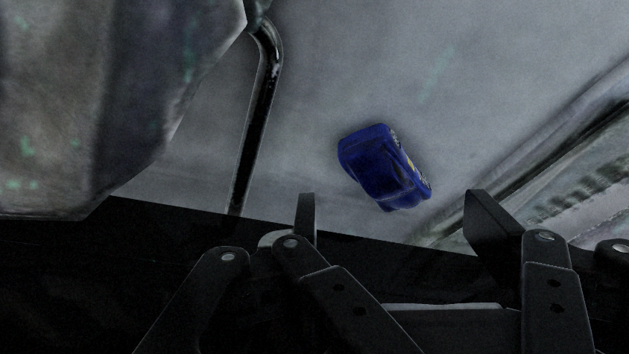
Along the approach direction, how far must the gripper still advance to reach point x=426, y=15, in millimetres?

approximately 17mm

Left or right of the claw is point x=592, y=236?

right

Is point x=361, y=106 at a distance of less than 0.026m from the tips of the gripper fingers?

no

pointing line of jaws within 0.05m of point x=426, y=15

no

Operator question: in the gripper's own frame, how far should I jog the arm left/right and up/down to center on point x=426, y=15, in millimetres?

15mm right, 80mm up

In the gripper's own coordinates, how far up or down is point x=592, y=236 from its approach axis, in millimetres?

42mm down

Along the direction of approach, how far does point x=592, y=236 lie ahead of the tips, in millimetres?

approximately 48mm

